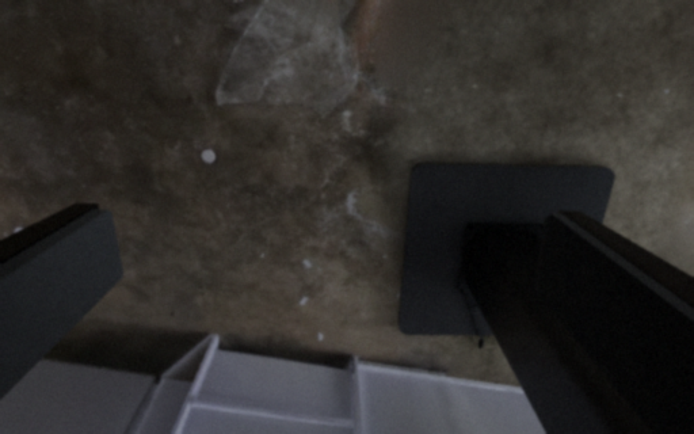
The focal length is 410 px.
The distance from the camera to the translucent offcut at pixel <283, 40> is 89cm.
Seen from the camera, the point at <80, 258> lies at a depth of 7cm.
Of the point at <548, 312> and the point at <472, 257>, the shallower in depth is the point at <548, 312>.
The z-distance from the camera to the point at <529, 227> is 101cm.
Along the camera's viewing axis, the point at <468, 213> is 101cm out.
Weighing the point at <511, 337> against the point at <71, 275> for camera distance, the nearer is the point at <71, 275>.
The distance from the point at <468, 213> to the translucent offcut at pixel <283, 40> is 58cm.
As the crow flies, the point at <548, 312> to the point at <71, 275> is 76cm.
